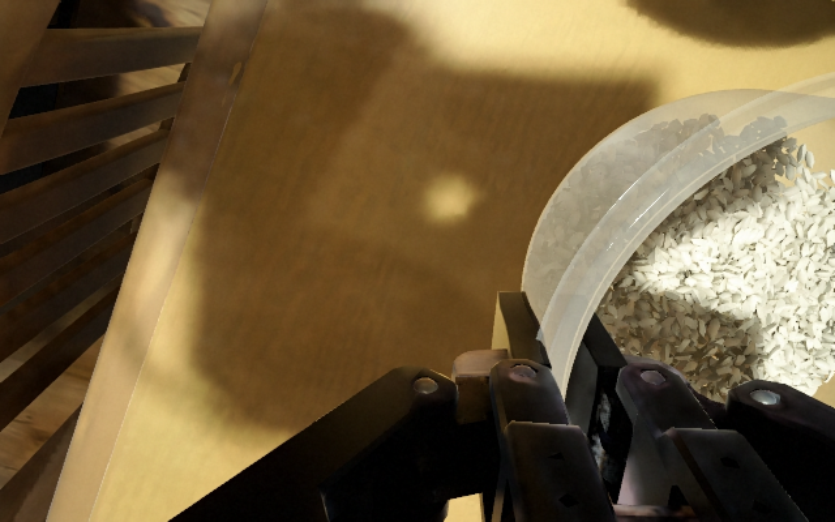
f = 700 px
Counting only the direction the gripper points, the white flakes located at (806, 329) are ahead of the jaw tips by 0.039 m.
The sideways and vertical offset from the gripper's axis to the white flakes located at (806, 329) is 0.093 m right and 0.020 m down.
